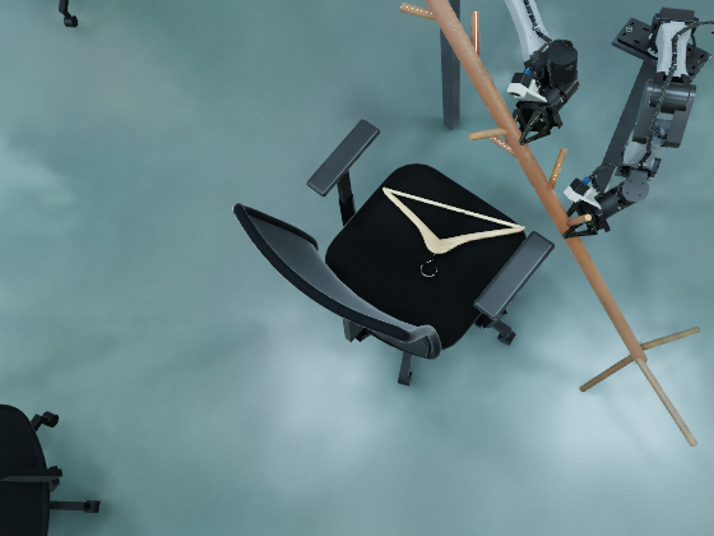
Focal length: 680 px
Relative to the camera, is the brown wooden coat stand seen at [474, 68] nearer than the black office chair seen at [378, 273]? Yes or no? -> Yes.
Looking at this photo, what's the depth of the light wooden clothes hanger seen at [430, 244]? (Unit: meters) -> Roughly 2.07 m.
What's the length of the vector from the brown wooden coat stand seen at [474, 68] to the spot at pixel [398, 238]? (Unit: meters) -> Roughly 0.79 m.
